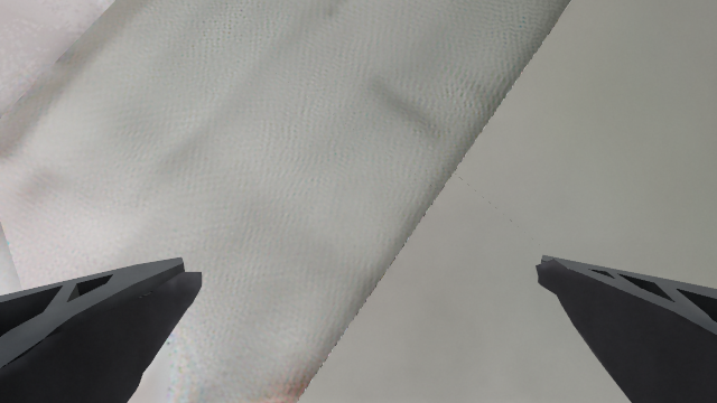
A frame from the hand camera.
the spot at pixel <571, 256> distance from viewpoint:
0.166 m
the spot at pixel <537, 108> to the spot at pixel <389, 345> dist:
0.106 m
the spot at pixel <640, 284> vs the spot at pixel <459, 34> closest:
the spot at pixel <640, 284>
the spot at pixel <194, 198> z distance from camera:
0.171 m
